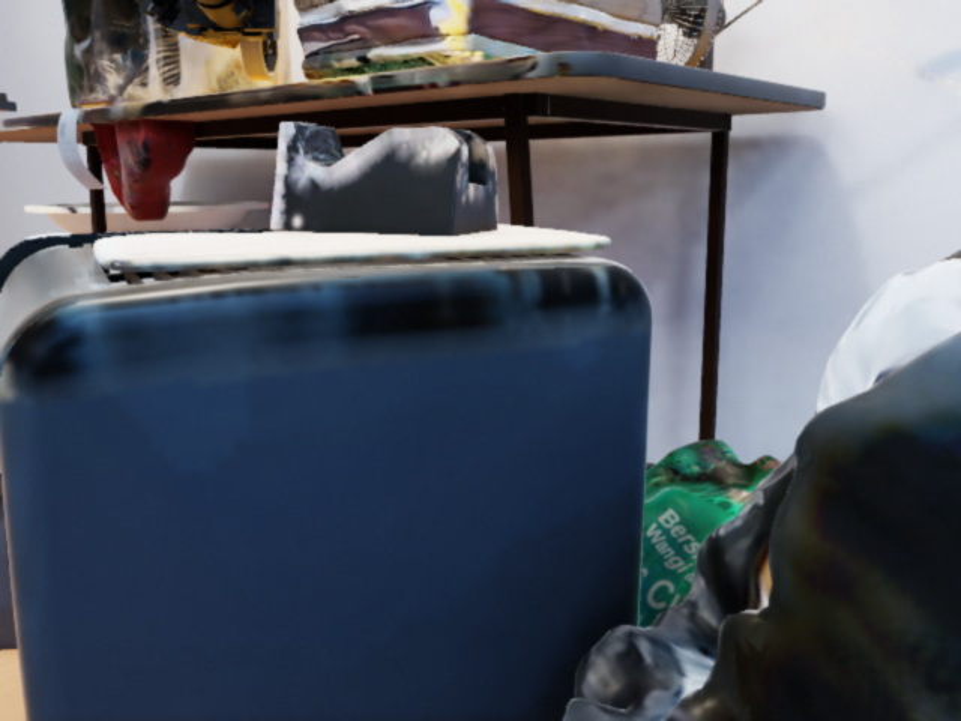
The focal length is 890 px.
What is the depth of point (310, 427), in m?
0.47
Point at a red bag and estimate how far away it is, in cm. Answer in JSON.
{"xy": [159, 153], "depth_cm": 121.3}
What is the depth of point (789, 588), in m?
0.28
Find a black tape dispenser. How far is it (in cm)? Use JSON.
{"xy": [314, 184], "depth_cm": 65.0}
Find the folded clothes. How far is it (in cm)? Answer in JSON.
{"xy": [461, 42], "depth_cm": 83.9}
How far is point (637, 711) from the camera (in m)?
0.46
